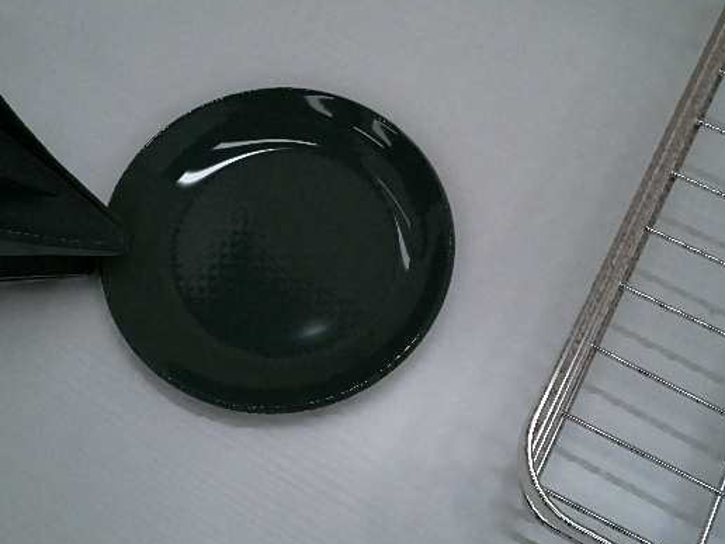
Work out how far the silver wire dish rack seen at (547, 513) is from the camera's viewpoint. Report lengths in m.

The silver wire dish rack seen at (547, 513) sits about 0.241 meters away.

What's the range from the camera to point (162, 68)? Report lengths in m.

That's 0.422 meters.

How far away from the viewer does the black plate seen at (284, 196) sit? Report lengths in m.

0.394 meters, roughly.

Please report the distance between the lens and point (281, 277). Report lengths in m.

0.380 meters, roughly.

Give me the direct distance from the black plate seen at (284, 196) to the silver wire dish rack seen at (547, 513). Report lengths in m.

Around 0.204 meters.

Camera-to-point (526, 173) range? Report lengths in m.

0.404 meters, roughly.

